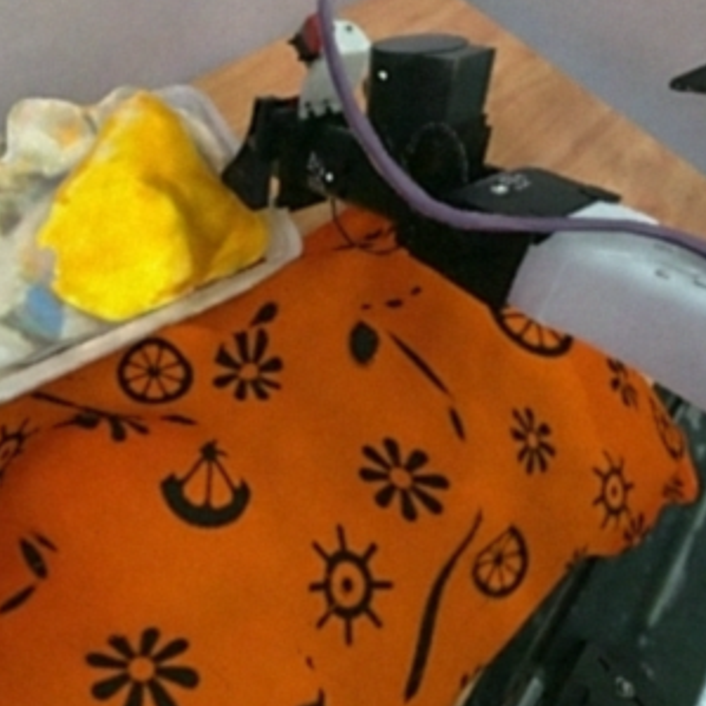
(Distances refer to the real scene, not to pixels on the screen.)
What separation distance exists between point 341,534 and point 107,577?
15.2cm

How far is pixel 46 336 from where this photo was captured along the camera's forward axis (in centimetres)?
34.2

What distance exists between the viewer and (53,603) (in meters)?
0.255

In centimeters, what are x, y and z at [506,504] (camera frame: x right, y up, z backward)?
(8.3, -8.7, -39.9)

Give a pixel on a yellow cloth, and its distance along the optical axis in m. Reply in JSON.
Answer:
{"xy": [140, 251], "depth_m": 0.354}

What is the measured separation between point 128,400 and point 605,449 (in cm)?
37.6

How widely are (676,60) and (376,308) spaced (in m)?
0.840

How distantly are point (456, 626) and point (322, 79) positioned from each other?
0.390 meters

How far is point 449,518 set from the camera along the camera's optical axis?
0.377 metres

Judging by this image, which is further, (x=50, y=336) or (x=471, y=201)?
(x=50, y=336)

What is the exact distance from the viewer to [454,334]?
421mm

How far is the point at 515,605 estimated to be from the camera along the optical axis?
43.1cm

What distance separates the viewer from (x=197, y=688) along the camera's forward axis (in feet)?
0.974

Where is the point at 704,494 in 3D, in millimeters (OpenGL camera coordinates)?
(346, -125, -736)

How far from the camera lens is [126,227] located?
13.43 inches

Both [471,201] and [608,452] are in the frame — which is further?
[608,452]

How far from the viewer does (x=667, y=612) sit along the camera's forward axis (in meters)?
0.664
